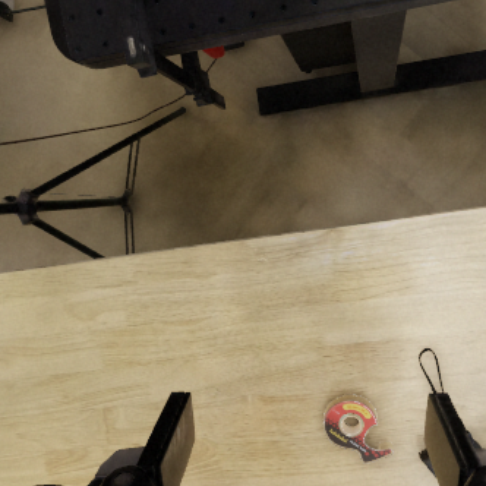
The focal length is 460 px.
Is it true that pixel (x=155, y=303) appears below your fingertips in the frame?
no
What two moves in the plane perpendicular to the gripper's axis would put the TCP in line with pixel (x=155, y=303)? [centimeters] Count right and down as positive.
-19.2, 13.0
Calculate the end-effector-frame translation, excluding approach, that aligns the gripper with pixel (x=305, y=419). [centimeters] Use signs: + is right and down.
-0.9, 26.3
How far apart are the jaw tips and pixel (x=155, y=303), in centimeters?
43.0
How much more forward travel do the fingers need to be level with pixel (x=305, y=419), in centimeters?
31.6
